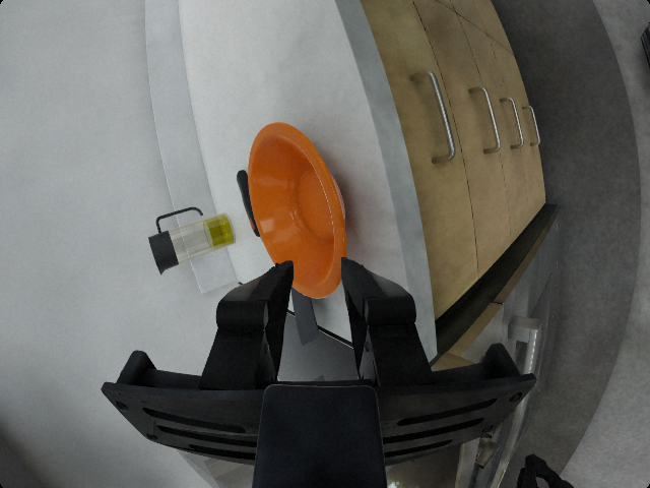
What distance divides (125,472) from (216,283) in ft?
2.412

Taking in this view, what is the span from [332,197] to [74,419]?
92.0cm

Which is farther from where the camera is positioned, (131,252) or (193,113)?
(193,113)

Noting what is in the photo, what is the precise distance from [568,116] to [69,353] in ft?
5.058

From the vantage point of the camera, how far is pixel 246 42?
293 millimetres

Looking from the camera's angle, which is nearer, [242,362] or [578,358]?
[242,362]

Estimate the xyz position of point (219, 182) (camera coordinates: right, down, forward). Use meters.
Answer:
(-0.229, -0.134, 0.566)

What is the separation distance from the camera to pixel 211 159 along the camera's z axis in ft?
1.874

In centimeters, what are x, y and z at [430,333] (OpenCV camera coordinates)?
(9.9, 8.5, 24.1)

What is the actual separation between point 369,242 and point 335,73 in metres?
0.146

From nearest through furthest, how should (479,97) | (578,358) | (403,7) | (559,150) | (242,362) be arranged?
(242,362)
(403,7)
(479,97)
(559,150)
(578,358)

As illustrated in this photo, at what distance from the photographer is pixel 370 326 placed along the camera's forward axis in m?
0.096

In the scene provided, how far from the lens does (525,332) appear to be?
0.308 meters

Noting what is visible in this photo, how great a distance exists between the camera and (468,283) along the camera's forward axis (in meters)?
0.332

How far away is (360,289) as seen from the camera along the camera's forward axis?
10.8cm

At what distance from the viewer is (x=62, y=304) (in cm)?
46.0

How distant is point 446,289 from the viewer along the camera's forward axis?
0.981ft
